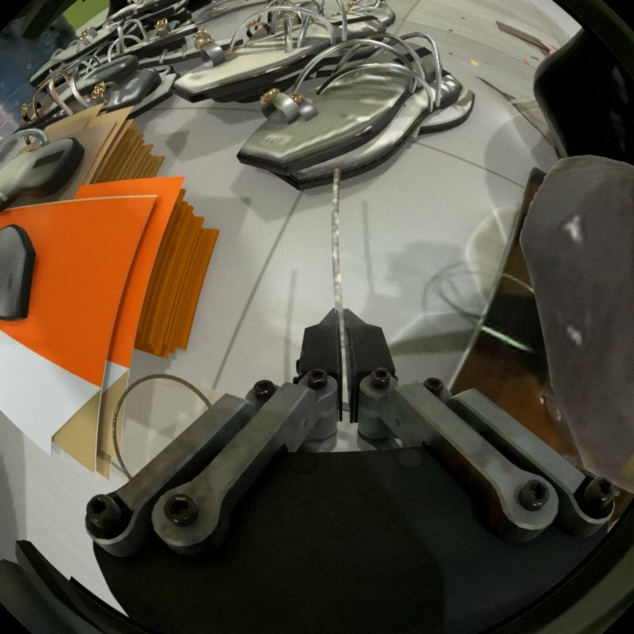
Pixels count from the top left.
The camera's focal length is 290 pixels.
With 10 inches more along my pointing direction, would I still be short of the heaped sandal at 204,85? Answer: no
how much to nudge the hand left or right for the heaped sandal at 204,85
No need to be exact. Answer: left: 5 inches
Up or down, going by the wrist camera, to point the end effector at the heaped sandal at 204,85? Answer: up
